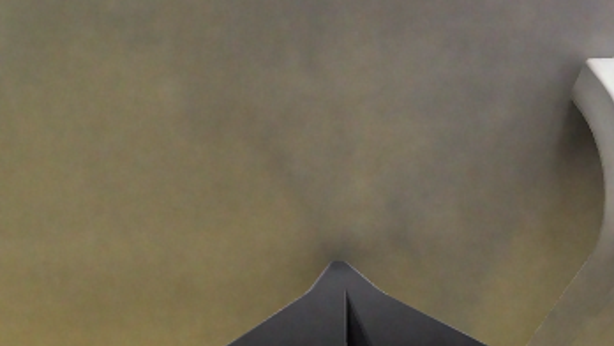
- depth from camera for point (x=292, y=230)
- 10.5 cm
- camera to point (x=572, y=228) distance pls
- 11.1 cm
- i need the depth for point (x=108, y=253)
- 10.7 cm
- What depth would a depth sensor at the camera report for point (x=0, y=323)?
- 12.4 cm
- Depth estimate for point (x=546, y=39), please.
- 7.7 cm
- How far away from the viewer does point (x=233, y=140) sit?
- 8.7 cm
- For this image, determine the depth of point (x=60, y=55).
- 7.5 cm
